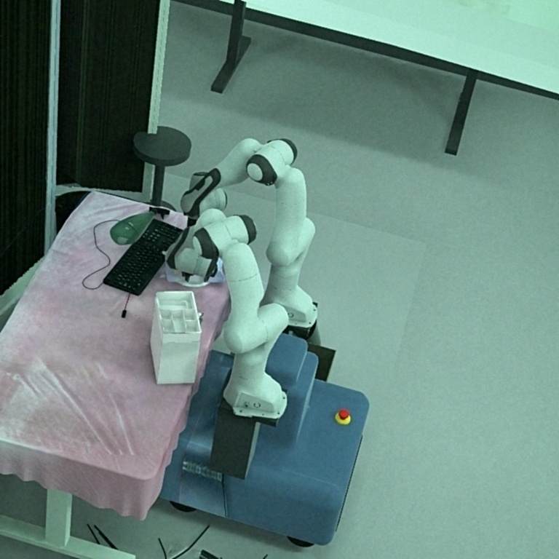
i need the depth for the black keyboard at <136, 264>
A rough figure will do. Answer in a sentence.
The camera is 16 ft from the black keyboard at <136, 264>.
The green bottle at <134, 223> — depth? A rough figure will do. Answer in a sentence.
I'd estimate 16 ft.
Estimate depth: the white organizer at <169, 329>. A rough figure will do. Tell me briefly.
About 14 ft from the camera.
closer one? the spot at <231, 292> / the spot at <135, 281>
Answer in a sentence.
The spot at <231, 292> is in front.
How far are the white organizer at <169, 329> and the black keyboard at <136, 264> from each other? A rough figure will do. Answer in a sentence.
It's about 2 ft.
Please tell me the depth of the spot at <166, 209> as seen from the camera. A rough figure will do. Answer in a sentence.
The depth is 17 ft.
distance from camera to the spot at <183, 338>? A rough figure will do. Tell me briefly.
Maybe 14 ft.
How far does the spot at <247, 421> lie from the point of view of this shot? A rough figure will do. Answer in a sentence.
It's about 14 ft away.
